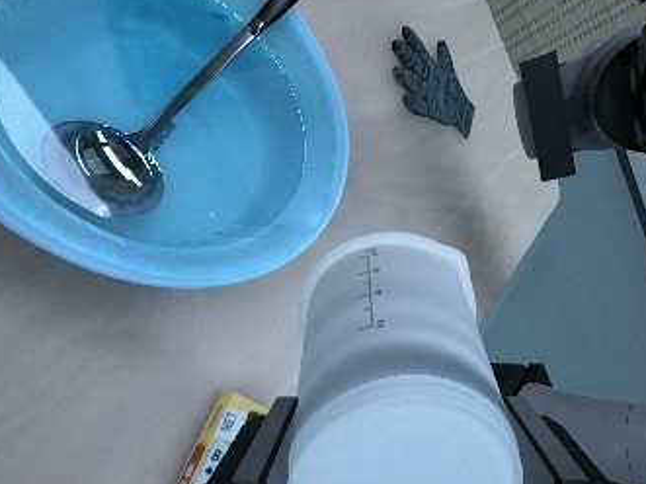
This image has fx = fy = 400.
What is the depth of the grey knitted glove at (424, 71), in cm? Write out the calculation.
True size ≈ 14.9 cm
Edge pixels: (404, 26), (449, 126)
Size in pixels = sqrt((449 - 404)^2 + (126 - 26)^2) = 110 px
Depth = focal length * true size / size in pixels = 400 * 14.9 / 110 = 54.2 cm
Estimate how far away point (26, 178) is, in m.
0.21
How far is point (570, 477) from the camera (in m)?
0.08
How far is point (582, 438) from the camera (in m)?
0.51
